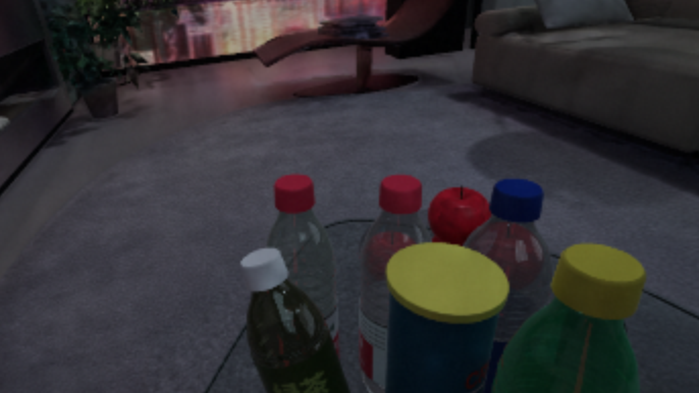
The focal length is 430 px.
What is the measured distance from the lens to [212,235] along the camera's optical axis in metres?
1.348

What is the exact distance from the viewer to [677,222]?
1.444 m

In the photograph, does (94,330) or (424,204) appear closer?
(94,330)

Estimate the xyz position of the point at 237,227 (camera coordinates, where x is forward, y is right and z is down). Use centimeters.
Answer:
(139.3, -39.3, 10.4)

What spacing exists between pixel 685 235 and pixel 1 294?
1.918 meters

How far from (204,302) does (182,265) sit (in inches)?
7.49

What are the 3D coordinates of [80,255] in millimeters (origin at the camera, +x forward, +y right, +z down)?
(1232, -870, 192)

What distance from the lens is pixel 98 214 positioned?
4.771 feet

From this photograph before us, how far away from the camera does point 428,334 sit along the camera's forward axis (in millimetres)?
271

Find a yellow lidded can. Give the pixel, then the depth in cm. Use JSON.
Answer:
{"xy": [447, 359], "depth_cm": 27.7}

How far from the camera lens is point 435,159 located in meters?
1.856

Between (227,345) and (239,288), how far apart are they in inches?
7.78

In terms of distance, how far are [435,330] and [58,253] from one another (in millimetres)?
1399

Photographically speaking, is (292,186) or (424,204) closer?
(292,186)

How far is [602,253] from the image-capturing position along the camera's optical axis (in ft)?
0.736

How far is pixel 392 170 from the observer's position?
5.824ft

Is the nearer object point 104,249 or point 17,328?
point 17,328

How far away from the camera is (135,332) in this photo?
96.7cm
